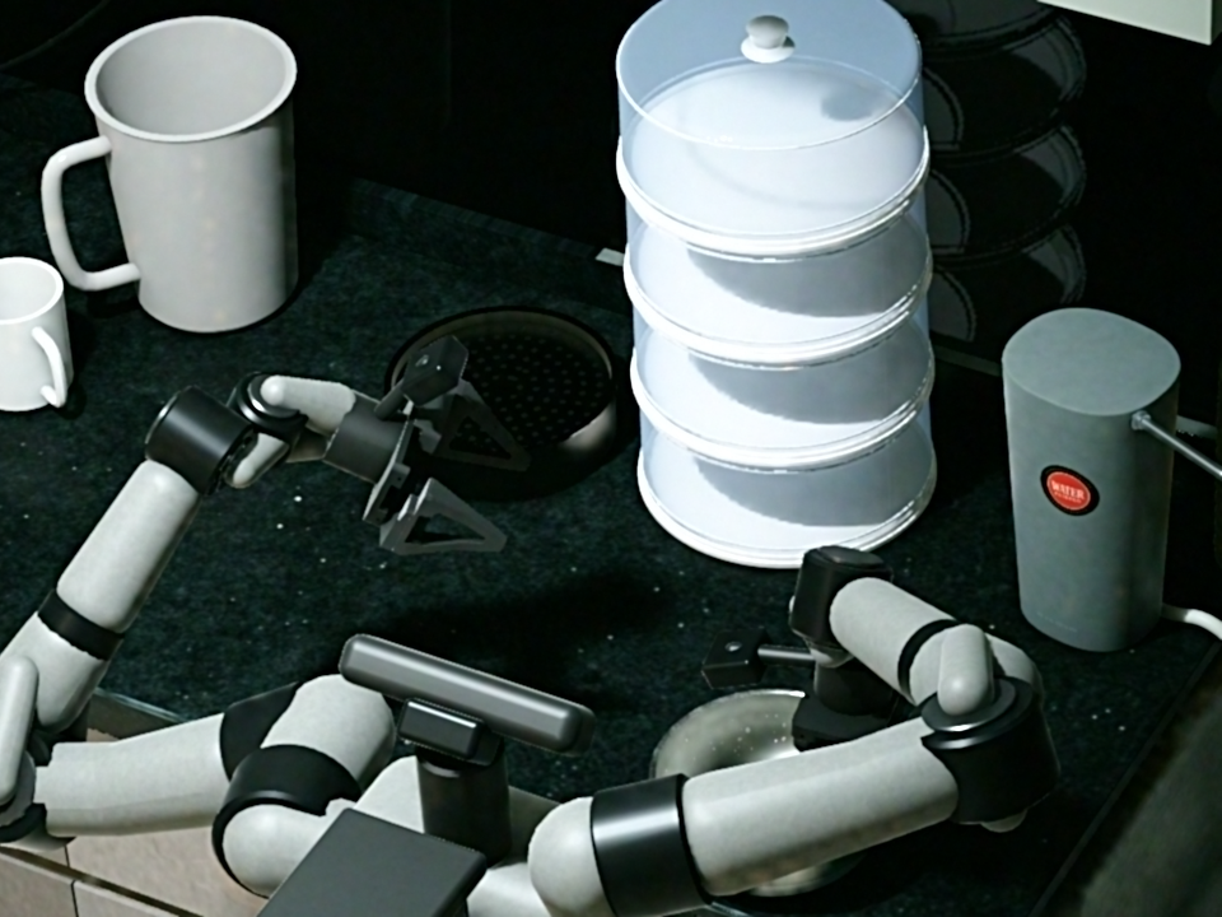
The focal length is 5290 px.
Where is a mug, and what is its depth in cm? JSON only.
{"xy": [14, 324], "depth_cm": 435.4}
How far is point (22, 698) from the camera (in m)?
3.821
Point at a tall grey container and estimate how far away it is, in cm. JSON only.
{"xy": [1087, 383], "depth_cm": 394.2}
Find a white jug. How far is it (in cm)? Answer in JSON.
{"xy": [177, 85], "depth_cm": 448.3}
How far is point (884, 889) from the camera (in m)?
3.908
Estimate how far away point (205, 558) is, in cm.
425.9
